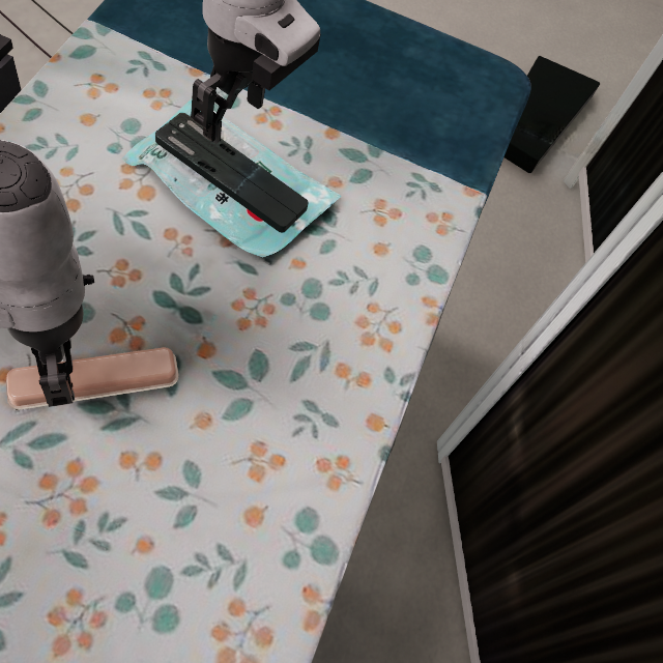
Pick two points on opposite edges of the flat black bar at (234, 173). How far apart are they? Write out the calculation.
Physical span: about 24.1 cm
Edge pixels: (165, 124), (298, 219)
Span in pixels = sqrt((298 - 165)^2 + (219 - 124)^2) = 163 px
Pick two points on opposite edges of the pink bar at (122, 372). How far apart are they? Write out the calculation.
Physical span: about 4.5 cm
Edge pixels: (119, 353), (125, 389)
Span in pixels = sqrt((125 - 119)^2 + (389 - 353)^2) = 36 px
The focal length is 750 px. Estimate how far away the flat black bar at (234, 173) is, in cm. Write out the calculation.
Depth = focal length * physical span / span in pixels = 750 * 24.1 / 163 = 110.9 cm
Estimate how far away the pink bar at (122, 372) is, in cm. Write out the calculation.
Depth = focal length * physical span / span in pixels = 750 * 4.5 / 36 = 93.8 cm
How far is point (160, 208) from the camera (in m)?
1.06
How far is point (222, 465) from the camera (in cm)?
89.6
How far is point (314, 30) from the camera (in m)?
0.82
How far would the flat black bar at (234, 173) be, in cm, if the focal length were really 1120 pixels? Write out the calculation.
Depth = focal length * physical span / span in pixels = 1120 * 24.1 / 163 = 165.6 cm
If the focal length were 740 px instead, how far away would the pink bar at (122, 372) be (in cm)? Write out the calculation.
Depth = focal length * physical span / span in pixels = 740 * 4.5 / 36 = 92.5 cm
